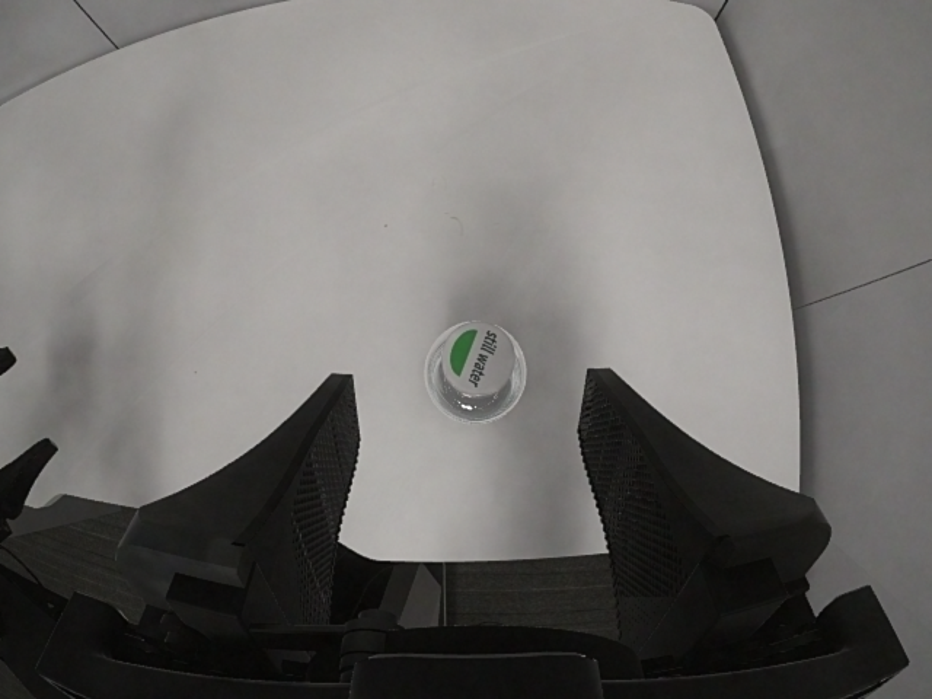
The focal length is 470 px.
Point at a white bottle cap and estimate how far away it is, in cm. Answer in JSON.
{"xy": [476, 357], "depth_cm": 19.2}
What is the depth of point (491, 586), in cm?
104.3
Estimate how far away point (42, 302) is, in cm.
38.4
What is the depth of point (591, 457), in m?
0.114
